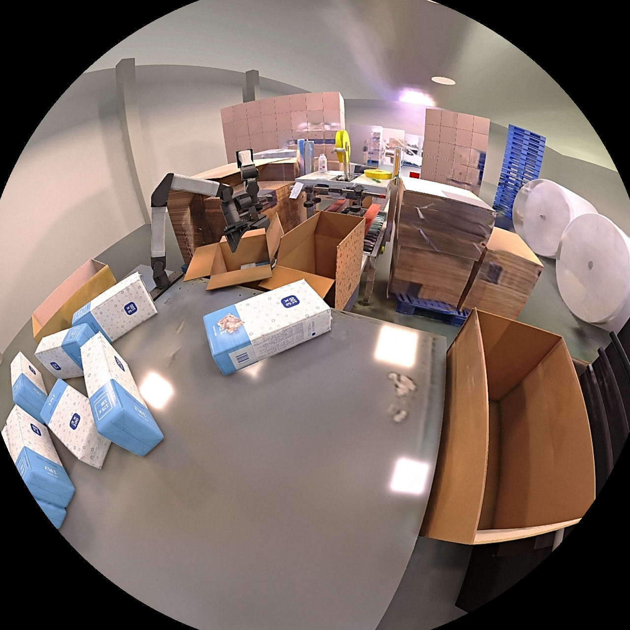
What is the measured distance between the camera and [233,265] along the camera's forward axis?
1.207m

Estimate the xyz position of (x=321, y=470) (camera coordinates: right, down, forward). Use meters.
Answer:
(0.013, 0.295, 0.370)

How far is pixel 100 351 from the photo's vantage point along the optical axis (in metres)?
0.384

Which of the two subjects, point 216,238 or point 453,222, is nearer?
point 453,222

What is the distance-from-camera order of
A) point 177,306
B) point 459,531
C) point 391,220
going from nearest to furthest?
point 459,531 < point 177,306 < point 391,220

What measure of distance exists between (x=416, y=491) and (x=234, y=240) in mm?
954

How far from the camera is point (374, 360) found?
55.6cm

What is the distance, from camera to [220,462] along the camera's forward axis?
375 millimetres

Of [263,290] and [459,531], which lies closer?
[459,531]

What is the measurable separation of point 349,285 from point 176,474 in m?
0.908

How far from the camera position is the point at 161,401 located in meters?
0.468

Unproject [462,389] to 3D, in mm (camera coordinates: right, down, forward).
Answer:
(342, 171, 441)

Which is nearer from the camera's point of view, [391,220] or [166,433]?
[166,433]

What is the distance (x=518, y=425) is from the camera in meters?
0.505

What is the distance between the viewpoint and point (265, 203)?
154.0cm

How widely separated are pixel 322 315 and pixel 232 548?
560mm

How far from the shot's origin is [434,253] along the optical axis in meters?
1.403

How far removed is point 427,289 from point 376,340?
122.6 centimetres

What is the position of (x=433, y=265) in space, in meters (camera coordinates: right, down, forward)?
(0.834, -0.349, 1.459)

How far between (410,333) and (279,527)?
569 millimetres

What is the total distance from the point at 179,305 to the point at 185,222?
164.1cm

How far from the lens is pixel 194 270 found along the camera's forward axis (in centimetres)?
89.7

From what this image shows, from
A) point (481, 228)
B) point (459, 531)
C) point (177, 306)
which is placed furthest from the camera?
point (481, 228)
